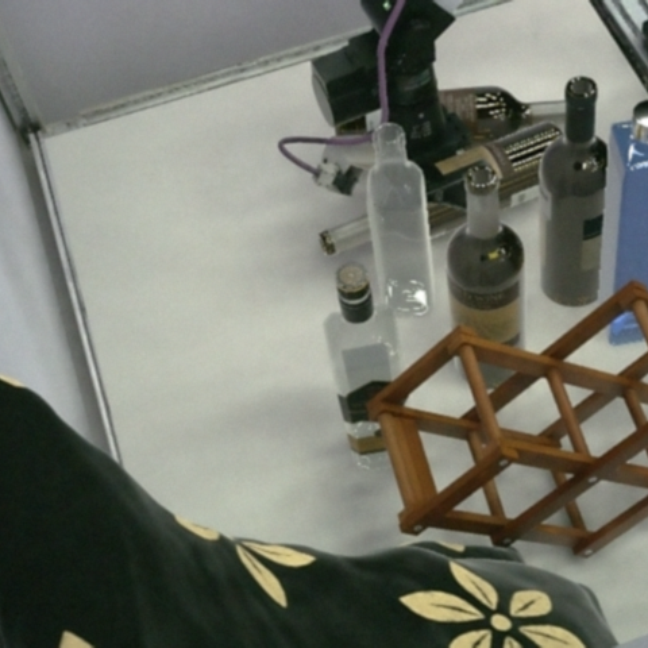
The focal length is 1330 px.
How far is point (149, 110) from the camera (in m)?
1.63
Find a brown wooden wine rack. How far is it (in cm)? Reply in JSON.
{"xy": [492, 462], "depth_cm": 105.8}
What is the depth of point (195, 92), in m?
1.68
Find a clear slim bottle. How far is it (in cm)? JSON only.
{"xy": [392, 218], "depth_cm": 128.7}
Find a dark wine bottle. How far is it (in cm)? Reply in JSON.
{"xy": [583, 189], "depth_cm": 126.2}
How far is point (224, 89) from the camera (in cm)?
164.5
